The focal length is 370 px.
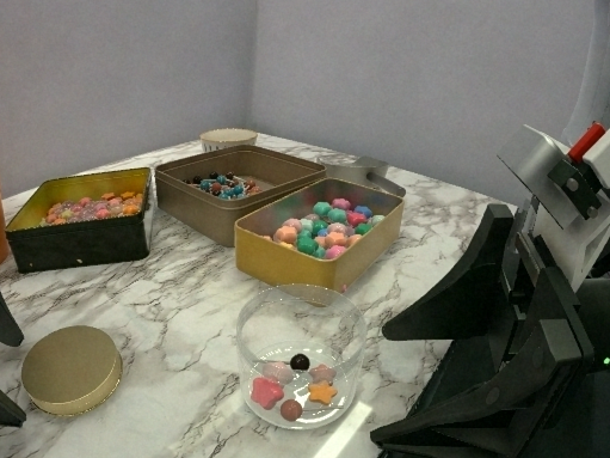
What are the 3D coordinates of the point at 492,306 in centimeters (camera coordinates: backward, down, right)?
(-22.9, 5.3, 13.2)

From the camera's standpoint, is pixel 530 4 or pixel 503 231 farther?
pixel 530 4

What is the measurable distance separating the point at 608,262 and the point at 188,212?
0.43 metres

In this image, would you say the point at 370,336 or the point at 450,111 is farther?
the point at 450,111

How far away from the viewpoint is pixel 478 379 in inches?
9.67

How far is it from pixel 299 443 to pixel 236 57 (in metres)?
0.95

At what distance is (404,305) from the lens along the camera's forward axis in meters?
0.33

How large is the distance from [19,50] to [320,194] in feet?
2.01

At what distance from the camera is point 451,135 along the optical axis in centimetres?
69.5

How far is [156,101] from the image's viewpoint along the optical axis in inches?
29.96

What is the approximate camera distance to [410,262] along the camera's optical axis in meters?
0.40

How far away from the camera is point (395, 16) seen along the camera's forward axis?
2.219 ft

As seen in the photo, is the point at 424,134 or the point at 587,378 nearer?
the point at 587,378

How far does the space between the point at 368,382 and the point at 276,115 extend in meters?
0.83

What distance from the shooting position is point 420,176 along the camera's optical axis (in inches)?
27.22

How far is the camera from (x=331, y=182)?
0.49 m

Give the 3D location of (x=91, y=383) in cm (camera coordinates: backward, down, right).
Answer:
(-20.7, 10.5, -14.8)
